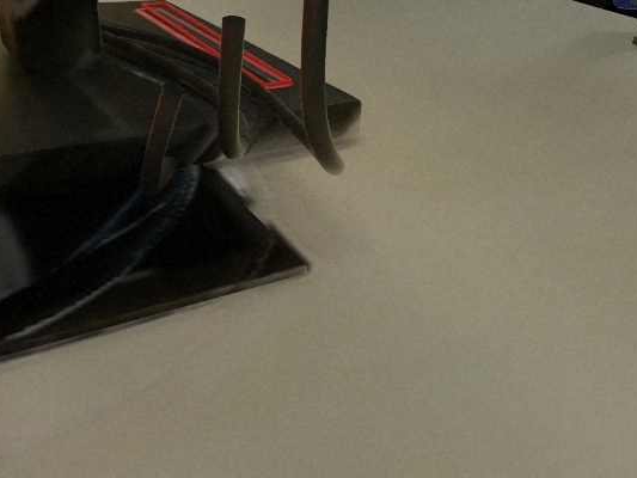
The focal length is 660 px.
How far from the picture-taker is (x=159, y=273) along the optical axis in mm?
202

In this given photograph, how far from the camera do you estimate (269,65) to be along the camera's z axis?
1.106ft

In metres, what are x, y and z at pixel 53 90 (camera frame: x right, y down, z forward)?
(-0.117, -0.066, 0.287)

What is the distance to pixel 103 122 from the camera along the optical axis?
0.847 feet

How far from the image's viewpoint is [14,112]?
10.30 inches

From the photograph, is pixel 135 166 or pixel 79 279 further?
pixel 135 166

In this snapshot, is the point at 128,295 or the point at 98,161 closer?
the point at 128,295

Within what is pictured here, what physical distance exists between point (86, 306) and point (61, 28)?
168mm

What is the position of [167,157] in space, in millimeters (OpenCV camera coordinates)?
(-59, -32, 254)

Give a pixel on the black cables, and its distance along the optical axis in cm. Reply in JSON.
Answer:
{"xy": [313, 12], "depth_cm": 15.1}

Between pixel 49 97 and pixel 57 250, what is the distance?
0.101 metres

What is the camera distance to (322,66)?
154mm

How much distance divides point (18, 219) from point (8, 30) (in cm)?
12.6

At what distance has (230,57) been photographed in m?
0.169

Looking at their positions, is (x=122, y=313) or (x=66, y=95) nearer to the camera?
(x=122, y=313)

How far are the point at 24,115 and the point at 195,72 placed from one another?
0.293ft

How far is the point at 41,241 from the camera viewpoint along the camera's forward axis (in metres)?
0.212

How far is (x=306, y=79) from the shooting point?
15.4 centimetres
